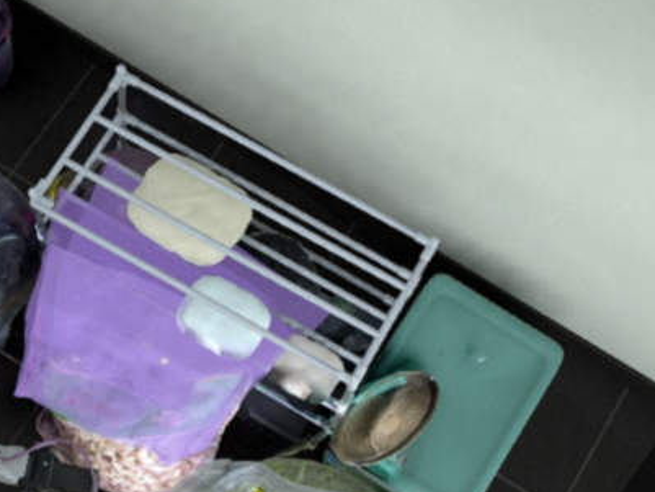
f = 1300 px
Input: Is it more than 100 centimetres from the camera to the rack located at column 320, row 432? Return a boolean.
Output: true
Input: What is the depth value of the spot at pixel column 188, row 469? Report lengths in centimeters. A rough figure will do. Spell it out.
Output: two hundred forty-six centimetres
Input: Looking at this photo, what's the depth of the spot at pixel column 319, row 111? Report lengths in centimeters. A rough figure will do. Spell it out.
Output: two hundred thirty-eight centimetres
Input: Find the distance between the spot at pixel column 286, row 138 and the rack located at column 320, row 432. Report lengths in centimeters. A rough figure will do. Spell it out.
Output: fifty-nine centimetres
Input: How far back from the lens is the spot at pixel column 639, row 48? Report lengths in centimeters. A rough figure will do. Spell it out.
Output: one hundred sixty-five centimetres
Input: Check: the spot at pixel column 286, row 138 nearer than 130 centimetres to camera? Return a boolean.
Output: false
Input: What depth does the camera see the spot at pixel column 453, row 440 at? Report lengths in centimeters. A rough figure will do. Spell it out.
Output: two hundred thirty-six centimetres
